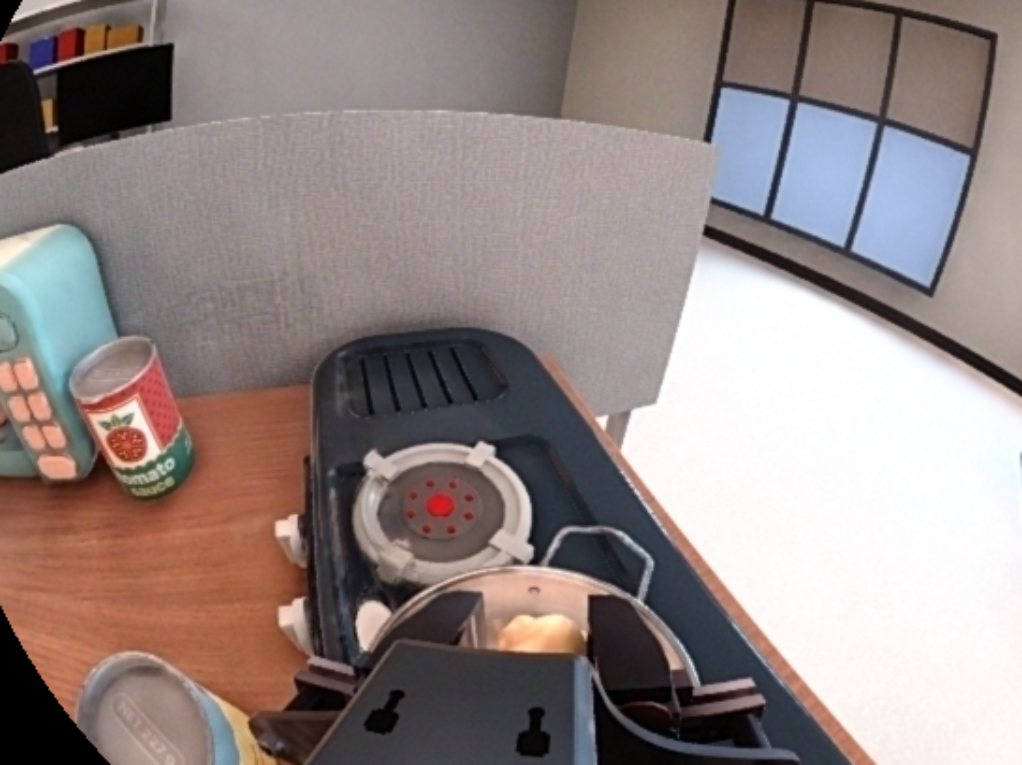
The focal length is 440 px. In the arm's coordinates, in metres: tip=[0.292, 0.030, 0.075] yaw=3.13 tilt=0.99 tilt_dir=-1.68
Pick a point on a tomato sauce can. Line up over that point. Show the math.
Tomato sauce can: pixel (137, 389)
Going straight down, the gripper lands at: (529, 658)
Error right in the picture ≈ -0.227 m
Error up in the picture ≈ 0.065 m
Picture right, in the arm's axes = (cos(yaw), sin(yaw)) = (cos(3.13), sin(3.13)) = (-1.000, 0.012)
Picture up, in the arm's axes = (-sin(yaw), cos(yaw)) = (-0.012, -1.000)
Move = error right × picture right + error up × picture up = -0.227 × (-1.000, 0.012) + 0.065 × (-0.012, -1.000) = (0.226, -0.068) m
Target = tip + move = (0.292, 0.030) + (0.226, -0.068) = (0.518, -0.038) m
Length of the move = √(0.226² + (-0.068)²) = 0.236 m
Lined up to begin with (within 0.02 m)? 0.236 ≥ 0.02, so no
